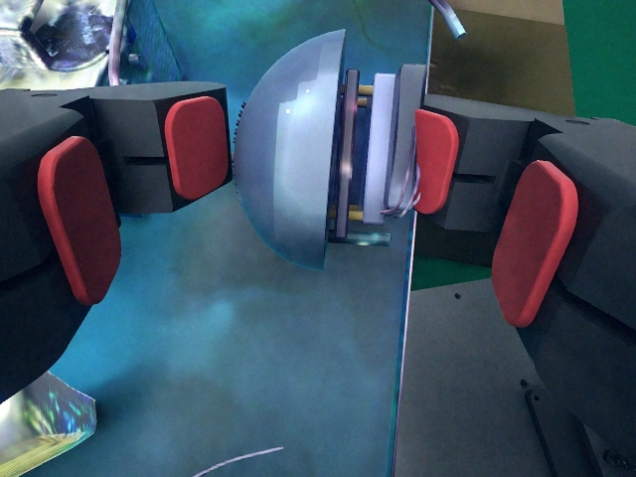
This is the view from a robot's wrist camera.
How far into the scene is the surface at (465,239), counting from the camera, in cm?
Roughly 89.1cm
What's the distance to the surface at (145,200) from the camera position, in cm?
Roughly 12.4cm
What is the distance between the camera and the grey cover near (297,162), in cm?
Roughly 11.6cm
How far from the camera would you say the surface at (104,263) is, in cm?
Roughly 8.5cm
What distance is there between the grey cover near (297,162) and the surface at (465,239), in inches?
Roughly 33.9in
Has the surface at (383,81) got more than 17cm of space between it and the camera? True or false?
False
